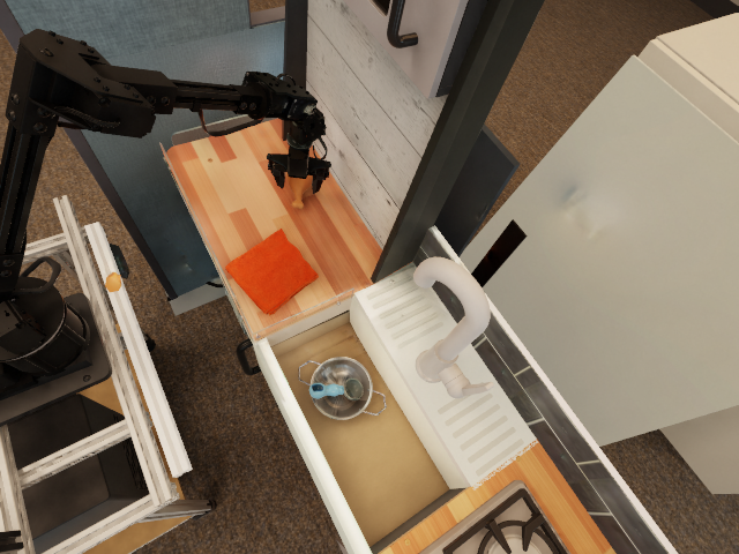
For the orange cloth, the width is 0.108 metres.
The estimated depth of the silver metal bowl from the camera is 0.657 metres.
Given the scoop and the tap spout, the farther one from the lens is the scoop.
